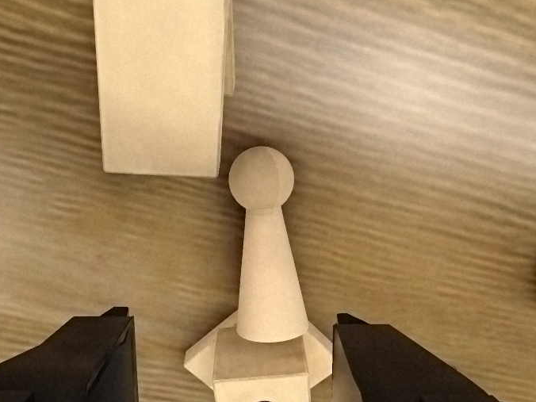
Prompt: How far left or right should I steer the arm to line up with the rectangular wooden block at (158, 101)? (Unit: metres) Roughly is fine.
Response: 0.02 m to the left

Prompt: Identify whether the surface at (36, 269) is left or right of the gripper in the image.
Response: Left

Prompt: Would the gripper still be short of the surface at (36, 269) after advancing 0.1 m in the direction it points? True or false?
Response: False

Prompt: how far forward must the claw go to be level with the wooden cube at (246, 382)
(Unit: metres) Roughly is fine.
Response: 0.05 m

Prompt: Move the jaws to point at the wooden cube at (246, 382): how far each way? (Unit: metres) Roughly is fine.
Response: 0.00 m to the right, 0.03 m down

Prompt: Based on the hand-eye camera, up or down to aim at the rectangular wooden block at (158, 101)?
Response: Up

